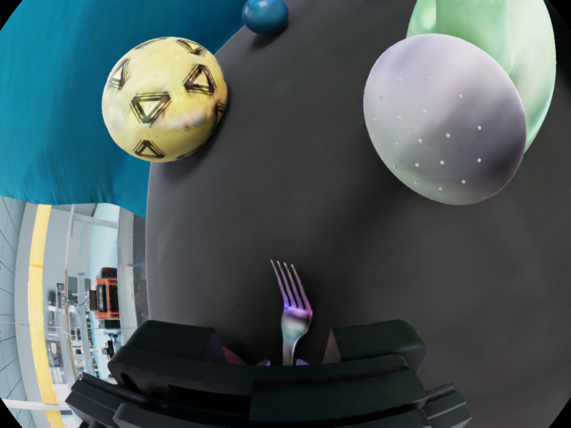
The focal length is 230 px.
**Which sits closer to the camera, the surface at (353, 60) or the green watering can at (483, 122), in this frame?**
green watering can at (483, 122)

**depth of the surface at (121, 11)
(Unit: centimeters) No need to be exact.**
20

**From where this photo was taken, how far away is the surface at (349, 153)? (Unit: centimeters) No need to be exact.**
15

**Depth estimate for the blue ball at (262, 15), please. (Unit: centimeters) No need to be exact.**
20

